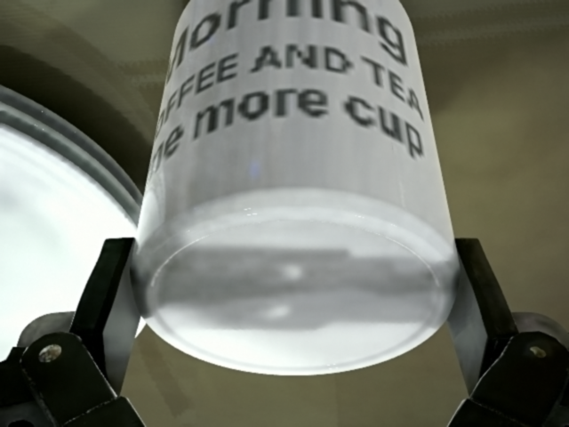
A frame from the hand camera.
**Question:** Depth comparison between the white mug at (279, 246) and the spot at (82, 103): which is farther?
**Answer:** The spot at (82, 103)

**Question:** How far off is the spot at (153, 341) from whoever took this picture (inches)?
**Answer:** Around 15.3 in

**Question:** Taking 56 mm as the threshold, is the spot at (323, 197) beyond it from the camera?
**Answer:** Yes

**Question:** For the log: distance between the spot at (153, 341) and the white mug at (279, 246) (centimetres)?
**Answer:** Around 26.9 cm

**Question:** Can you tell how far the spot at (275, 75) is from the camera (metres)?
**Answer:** Around 0.152 m

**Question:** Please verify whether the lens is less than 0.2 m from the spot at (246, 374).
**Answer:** No

